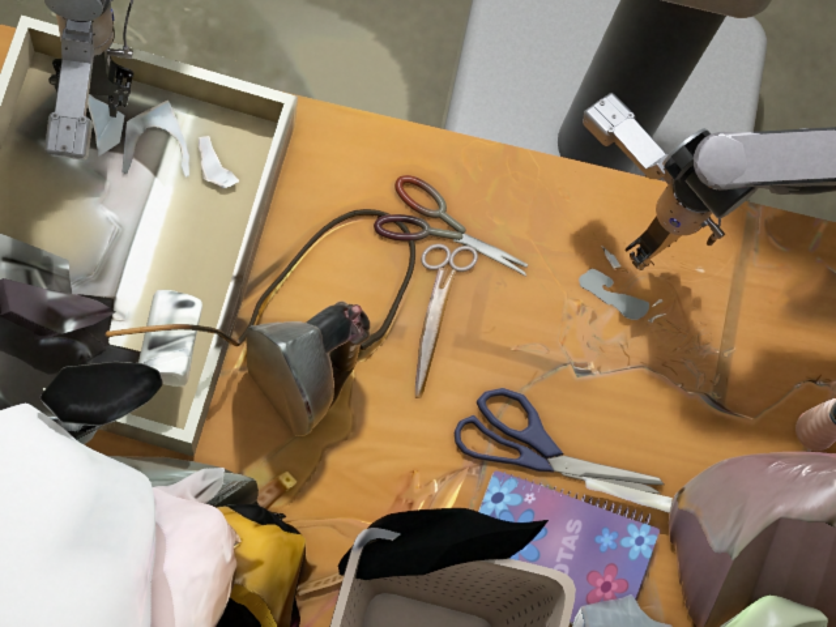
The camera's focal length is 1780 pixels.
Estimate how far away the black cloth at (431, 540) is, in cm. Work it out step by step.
Actual span ≈ 17.7 cm
Edge pixels: (365, 546), (537, 533)
Apparent span = sqrt((537 - 365)^2 + (546 - 533)^2) = 172 px
Depth = focal length * actual span / apparent span = 1780 * 17.7 / 172 = 183.2 cm
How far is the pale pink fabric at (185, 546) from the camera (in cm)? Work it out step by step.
Actual span ≈ 8.5 cm
Edge pixels: (155, 546), (233, 548)
Apparent span = sqrt((233 - 155)^2 + (548 - 546)^2) = 78 px
Depth = focal length * actual span / apparent span = 1780 * 8.5 / 78 = 194.0 cm
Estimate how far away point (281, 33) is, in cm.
304.2
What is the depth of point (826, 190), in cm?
183.2
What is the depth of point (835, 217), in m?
3.04
